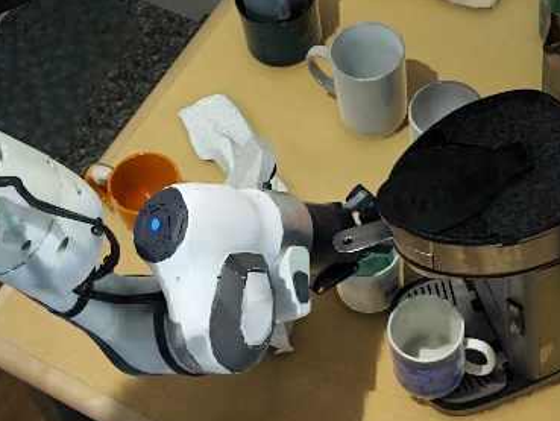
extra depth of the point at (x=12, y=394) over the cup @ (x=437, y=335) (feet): 3
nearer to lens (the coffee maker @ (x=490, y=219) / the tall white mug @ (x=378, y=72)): coffee maker
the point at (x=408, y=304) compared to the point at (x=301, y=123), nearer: point at (x=408, y=304)
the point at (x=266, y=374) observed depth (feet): 5
